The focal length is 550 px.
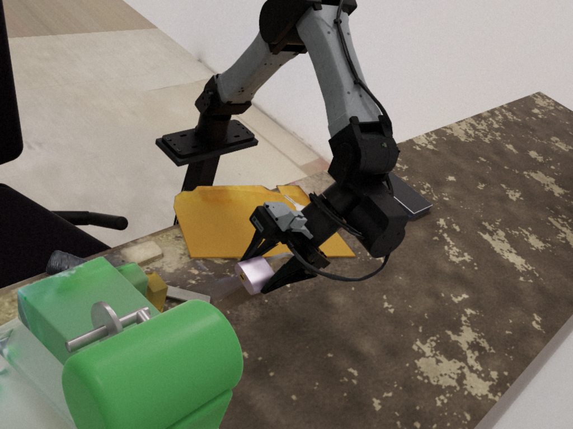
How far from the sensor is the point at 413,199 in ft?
3.89

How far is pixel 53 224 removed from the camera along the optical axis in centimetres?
135.8

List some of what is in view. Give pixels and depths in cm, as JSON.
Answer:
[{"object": "padlock", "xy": [245, 271], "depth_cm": 78.8}]

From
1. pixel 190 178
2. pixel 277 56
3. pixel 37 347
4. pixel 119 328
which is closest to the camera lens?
pixel 119 328

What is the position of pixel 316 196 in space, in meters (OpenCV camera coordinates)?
(0.042, -0.025, 0.768)

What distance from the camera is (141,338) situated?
1.664 ft

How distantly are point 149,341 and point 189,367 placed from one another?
0.145 feet

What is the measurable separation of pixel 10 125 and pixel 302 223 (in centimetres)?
102.7

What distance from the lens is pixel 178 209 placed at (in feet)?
3.16

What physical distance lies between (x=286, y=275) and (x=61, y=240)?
78.8cm

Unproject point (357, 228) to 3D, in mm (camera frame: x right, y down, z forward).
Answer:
(95, 19, 733)

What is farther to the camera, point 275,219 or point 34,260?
point 34,260

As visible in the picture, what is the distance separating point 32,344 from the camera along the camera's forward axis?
0.64 meters

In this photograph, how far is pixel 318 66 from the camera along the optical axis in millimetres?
765

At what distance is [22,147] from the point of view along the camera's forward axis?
4.778 ft

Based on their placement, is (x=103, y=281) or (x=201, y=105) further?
(x=201, y=105)

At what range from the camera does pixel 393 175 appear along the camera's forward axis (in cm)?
123.5

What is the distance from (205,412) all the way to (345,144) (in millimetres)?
373
